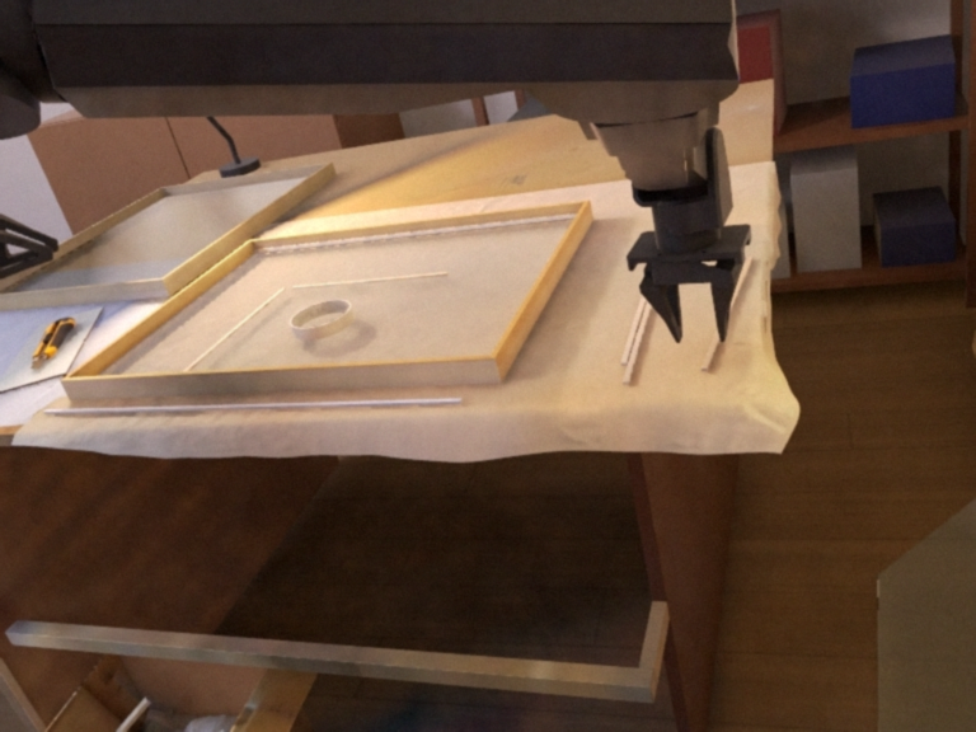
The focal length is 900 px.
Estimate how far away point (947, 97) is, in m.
2.285
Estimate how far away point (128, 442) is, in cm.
102.8
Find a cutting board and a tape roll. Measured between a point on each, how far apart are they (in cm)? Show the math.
Cutting board: at (23, 370), depth ~ 127.8 cm
Tape roll: at (320, 306), depth ~ 117.9 cm
Difference in the image plane ~ 45.0 cm
Depth difference = 127.8 - 117.9 = 9.9 cm
Straight-line distance = sqrt(difference in the image plane**2 + depth difference**2) = sqrt(45.0**2 + 9.9**2) = 46.1 cm
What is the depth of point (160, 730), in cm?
169.1
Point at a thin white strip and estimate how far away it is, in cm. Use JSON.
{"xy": [120, 409], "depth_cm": 107.9}
